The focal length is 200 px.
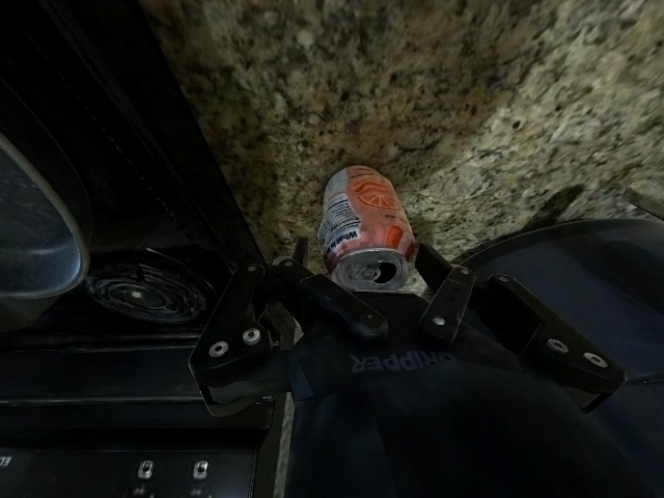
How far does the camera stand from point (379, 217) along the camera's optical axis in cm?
13.7

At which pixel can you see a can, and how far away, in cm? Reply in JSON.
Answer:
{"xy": [347, 236], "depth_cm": 12.9}

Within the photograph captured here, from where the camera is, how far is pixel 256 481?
9.76 inches

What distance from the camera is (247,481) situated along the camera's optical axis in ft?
0.80

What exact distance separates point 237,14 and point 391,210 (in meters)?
0.17

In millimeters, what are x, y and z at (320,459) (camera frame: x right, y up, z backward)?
(-2, -40, -38)

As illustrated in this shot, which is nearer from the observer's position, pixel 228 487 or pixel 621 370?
pixel 621 370

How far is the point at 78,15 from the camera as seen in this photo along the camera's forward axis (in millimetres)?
103

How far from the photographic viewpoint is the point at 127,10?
0.416ft

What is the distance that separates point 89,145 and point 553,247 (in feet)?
1.41

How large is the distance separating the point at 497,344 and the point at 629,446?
18.3 centimetres

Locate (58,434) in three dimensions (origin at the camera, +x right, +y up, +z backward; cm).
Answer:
(-41.5, -28.1, -30.8)

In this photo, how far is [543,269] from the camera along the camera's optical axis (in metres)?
0.22

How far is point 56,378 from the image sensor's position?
358 millimetres

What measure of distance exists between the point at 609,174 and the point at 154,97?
421 millimetres

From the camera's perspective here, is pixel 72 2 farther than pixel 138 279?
No

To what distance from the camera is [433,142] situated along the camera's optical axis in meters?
0.19

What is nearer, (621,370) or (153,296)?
(621,370)
